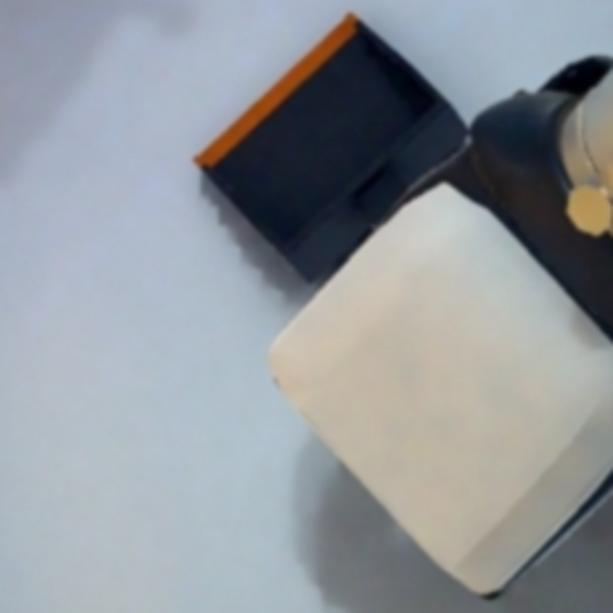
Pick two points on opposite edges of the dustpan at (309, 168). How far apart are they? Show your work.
True size ≈ 6.2 cm
Opposite edges: (251, 223), (416, 68)
Size in pixels = √((416 - 251)² + (223 - 68)²) = 226 px
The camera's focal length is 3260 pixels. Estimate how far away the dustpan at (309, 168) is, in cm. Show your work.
Distance = focal length · true size / size in pixels = 3260 · 6.2 / 226 = 89.4 cm
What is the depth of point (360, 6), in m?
0.938
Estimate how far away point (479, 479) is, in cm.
75.7
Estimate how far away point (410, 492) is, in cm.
77.1
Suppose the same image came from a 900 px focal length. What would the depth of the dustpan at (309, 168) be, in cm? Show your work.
Distance = focal length · true size / size in pixels = 900 · 6.2 / 226 = 24.7 cm
